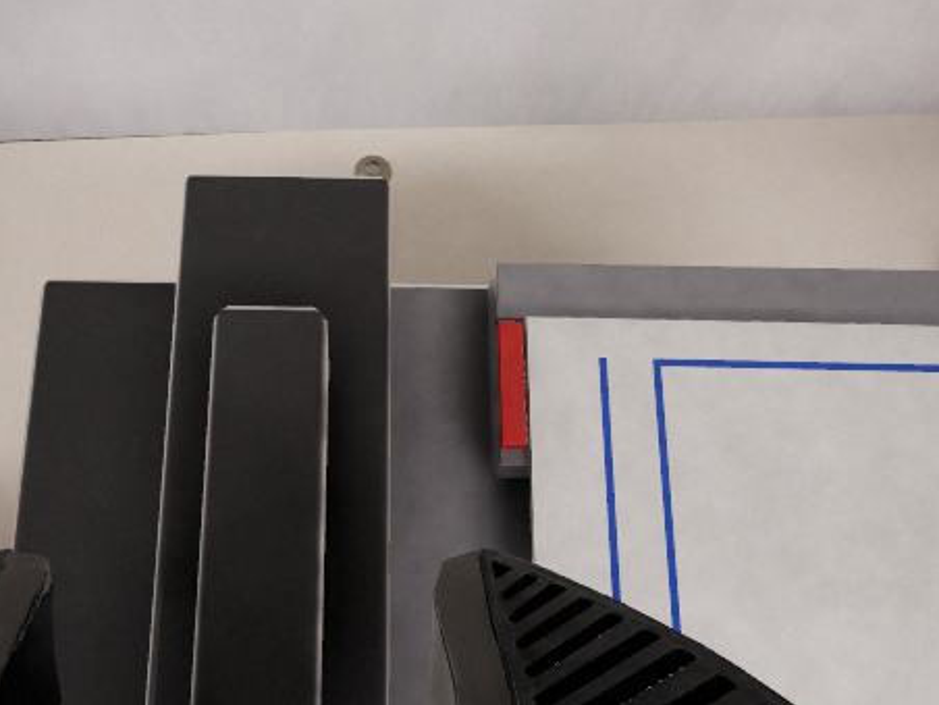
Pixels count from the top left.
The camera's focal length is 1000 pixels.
the spot at <393, 554> left/right of gripper: right
jaw alignment to the spot at <308, 296>: right: 5 millimetres and up: 30 millimetres
the spot at <582, 53> lateral side relative to the gripper: right
the spot at <308, 296> axial distance ahead of gripper: 53 millimetres
distance camera to the spot at <393, 554>: 187 millimetres
EE-frame vertical error the spot at <582, 53>: up: 67 millimetres
